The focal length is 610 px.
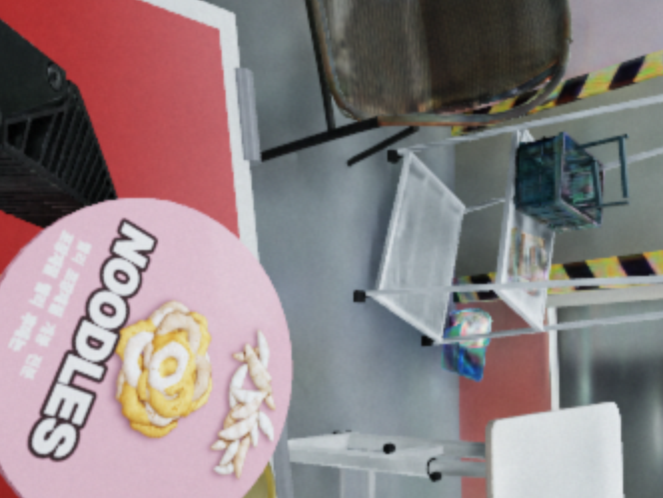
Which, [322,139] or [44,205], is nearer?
[44,205]

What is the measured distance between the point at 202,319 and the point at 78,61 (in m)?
0.170

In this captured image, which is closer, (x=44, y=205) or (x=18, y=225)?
(x=44, y=205)

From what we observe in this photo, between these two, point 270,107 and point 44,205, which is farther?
point 270,107

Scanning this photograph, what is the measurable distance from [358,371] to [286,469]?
1483mm

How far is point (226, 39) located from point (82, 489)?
270 mm

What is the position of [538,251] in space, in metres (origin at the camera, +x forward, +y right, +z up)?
(1.647, 0.569, -0.009)

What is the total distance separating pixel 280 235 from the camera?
5.375ft

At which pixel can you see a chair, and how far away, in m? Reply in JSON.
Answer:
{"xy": [414, 33], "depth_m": 1.535}

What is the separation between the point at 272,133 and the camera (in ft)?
5.492

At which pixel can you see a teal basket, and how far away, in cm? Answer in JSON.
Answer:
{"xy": [546, 189], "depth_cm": 164.5}

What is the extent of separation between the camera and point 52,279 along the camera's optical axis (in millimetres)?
140

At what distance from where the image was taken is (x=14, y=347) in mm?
131

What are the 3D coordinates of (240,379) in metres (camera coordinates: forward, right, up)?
(0.173, -0.026, -0.038)

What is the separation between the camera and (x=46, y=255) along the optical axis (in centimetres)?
14.0

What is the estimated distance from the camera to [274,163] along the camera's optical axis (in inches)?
65.46

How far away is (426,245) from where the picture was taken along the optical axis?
6.628ft

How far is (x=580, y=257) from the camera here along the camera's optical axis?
6.381 feet

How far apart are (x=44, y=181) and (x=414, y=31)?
1.504 meters
